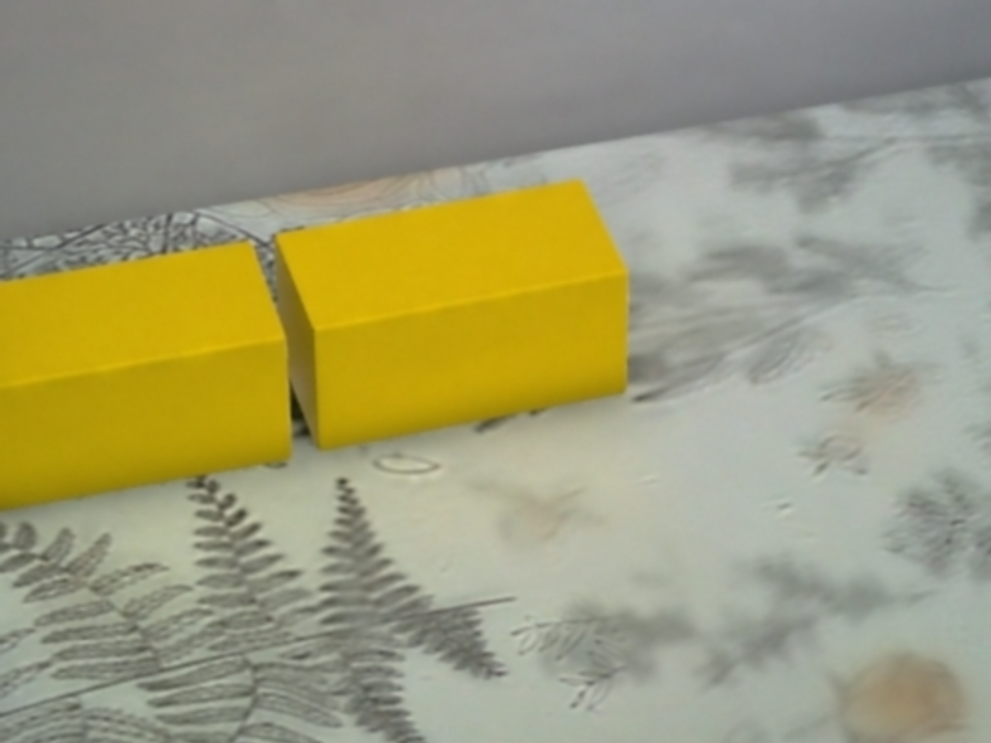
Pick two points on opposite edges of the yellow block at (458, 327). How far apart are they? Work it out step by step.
Real size ~ 3.4 cm
Endpoints: (436, 204), (476, 420)
Size in pixels = sqrt((476 - 436)**2 + (420 - 204)**2) = 220 px
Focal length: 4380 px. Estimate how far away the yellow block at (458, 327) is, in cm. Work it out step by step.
Depth = focal length * real size / size in pixels = 4380 * 3.4 / 220 = 67.7 cm
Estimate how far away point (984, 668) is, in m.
0.638
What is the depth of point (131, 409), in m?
0.657
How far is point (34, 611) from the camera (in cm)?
64.6
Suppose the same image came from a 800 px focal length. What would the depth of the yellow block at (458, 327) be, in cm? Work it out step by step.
Depth = focal length * real size / size in pixels = 800 * 3.4 / 220 = 12.4 cm
